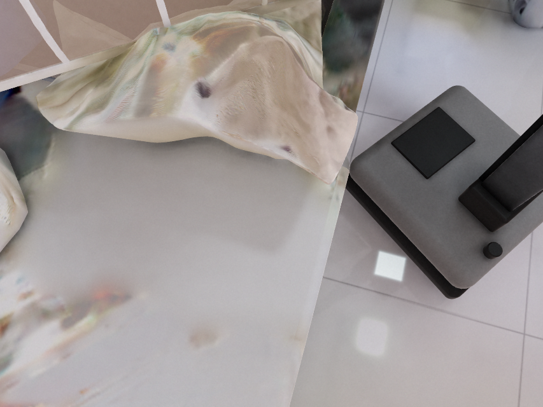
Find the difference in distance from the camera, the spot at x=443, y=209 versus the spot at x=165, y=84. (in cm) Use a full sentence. Relative to the spot at x=165, y=84, the spot at x=443, y=209 is further back by 80.5 centimeters.
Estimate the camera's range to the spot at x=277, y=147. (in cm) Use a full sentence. The z-distance from the camera to the spot at x=277, y=147 is 29.8 centimeters.
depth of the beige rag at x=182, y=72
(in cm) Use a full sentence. The depth at the beige rag at x=182, y=72 is 30.2 centimeters.
